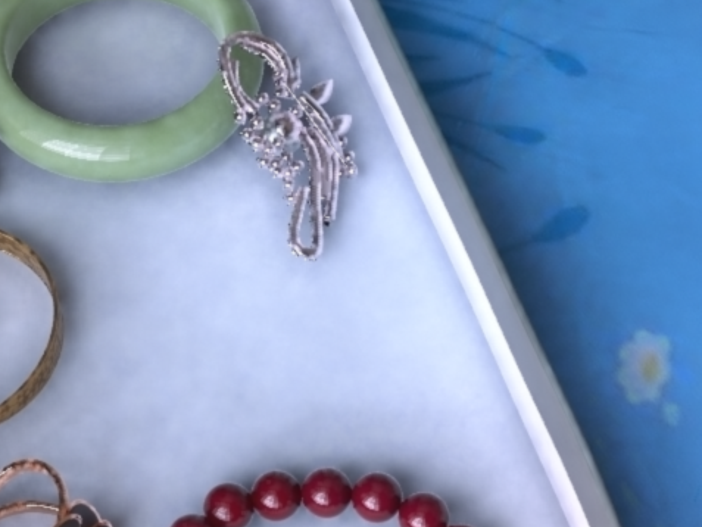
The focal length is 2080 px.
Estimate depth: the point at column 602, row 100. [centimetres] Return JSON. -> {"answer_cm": 58.8}
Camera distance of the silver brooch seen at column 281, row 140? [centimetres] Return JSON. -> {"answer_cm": 56.0}
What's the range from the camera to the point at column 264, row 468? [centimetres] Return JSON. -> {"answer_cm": 51.7}
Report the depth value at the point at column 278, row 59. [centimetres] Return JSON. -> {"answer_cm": 56.9}
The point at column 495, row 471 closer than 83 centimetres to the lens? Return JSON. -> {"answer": true}
